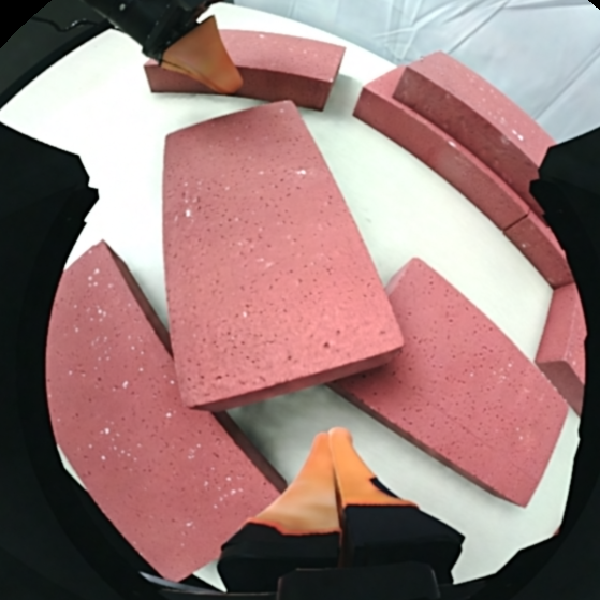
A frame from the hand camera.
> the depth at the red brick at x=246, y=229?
0.176 m
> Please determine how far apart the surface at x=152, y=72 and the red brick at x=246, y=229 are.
0.311 m
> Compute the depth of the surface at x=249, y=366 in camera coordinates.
0.143 m
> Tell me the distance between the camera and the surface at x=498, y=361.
0.204 m
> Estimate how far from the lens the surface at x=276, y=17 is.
0.402 m
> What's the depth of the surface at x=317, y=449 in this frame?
0.093 m
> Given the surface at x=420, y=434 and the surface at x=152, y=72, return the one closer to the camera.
the surface at x=420, y=434
